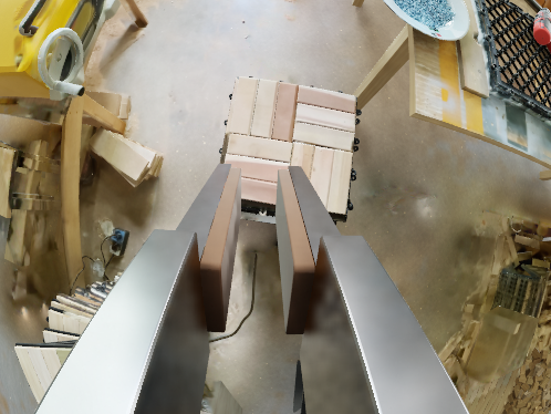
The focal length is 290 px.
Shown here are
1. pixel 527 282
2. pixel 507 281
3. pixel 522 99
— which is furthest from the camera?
pixel 507 281

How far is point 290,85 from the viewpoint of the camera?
0.63 metres

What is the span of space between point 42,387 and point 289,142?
797 millimetres

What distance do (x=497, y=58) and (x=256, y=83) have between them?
54.0cm

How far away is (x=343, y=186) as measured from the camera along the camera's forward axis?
2.068ft

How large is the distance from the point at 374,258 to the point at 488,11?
0.74 metres

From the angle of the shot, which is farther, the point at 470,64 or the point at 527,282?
the point at 527,282

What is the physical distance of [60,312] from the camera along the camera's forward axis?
51.6cm

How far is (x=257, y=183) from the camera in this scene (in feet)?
2.03

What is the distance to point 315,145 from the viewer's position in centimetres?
63.1

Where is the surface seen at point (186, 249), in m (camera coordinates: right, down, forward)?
(-0.010, 0.005, 0.033)

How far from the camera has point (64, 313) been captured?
1.695 ft

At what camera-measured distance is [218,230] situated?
0.05m

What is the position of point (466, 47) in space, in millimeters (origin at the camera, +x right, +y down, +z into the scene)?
(380, -306, 425)

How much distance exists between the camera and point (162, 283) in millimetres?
27

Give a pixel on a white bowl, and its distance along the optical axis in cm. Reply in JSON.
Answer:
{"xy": [461, 20], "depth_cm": 40.5}

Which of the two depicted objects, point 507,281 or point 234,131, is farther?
point 507,281

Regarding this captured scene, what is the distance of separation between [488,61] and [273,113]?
48.5 cm
